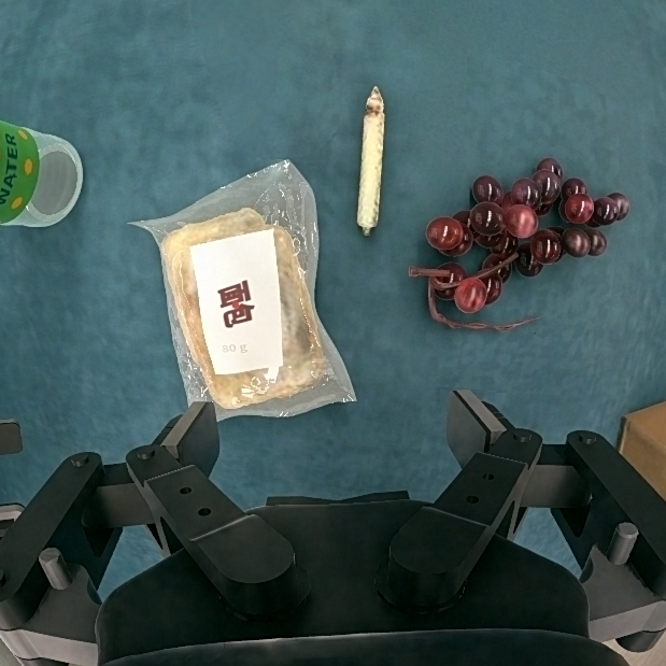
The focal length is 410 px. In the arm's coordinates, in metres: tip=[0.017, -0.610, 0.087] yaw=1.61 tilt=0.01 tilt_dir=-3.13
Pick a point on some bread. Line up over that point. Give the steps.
Bread: pixel (225, 312)
Going straight down, the gripper lands at: (328, 358)
Gap right in the image ≈ -0.053 m
Gap up in the image ≈ 0.031 m
Image right, in the arm's axes = (cos(yaw), sin(yaw)) = (cos(1.61), sin(1.61)) = (-0.039, 0.999)
Image up, in the arm's axes = (-sin(yaw), cos(yaw)) = (-0.999, -0.039)
Move = gap right × image right + gap up × image up = -0.053 × (-0.039, 0.999) + 0.031 × (-0.999, -0.039) = (-0.029, -0.054) m
Goal = tip + move = (0.017, -0.610) + (-0.029, -0.054) = (-0.012, -0.664) m
Length of the move = √((-0.029)² + (-0.054)²) = 0.061 m
Lined up to begin with (within 0.02 m)? 0.061 ≥ 0.02, so no
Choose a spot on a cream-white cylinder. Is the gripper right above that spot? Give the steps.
Cream-white cylinder: pixel (372, 138)
Going straight down, the gripper lands at: (328, 358)
Gap right in the image ≈ 0.033 m
Gap up in the image ≈ 0.127 m
Image right, in the arm's axes = (cos(yaw), sin(yaw)) = (cos(1.61), sin(1.61)) = (-0.039, 0.999)
Image up, in the arm's axes = (-sin(yaw), cos(yaw)) = (-0.999, -0.039)
Move = gap right × image right + gap up × image up = 0.033 × (-0.039, 0.999) + 0.127 × (-0.999, -0.039) = (-0.128, 0.028) m
Goal = tip + move = (0.017, -0.610) + (-0.128, 0.028) = (-0.111, -0.582) m
Length of the move = √((-0.128)² + 0.028²) = 0.131 m
Lined up (within 0.02 m)? 0.131 ≥ 0.02, so no
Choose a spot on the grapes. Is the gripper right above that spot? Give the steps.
Grapes: pixel (501, 244)
Going straight down, the gripper lands at: (328, 358)
Gap right in the image ≈ 0.111 m
Gap up in the image ≈ 0.061 m
Image right, in the arm's axes = (cos(yaw), sin(yaw)) = (cos(1.61), sin(1.61)) = (-0.039, 0.999)
Image up, in the arm's axes = (-sin(yaw), cos(yaw)) = (-0.999, -0.039)
Move = gap right × image right + gap up × image up = 0.111 × (-0.039, 0.999) + 0.061 × (-0.999, -0.039) = (-0.065, 0.109) m
Goal = tip + move = (0.017, -0.610) + (-0.065, 0.109) = (-0.048, -0.501) m
Length of the move = √((-0.065)² + 0.109²) = 0.127 m
Lined up (within 0.02 m)? 0.127 ≥ 0.02, so no
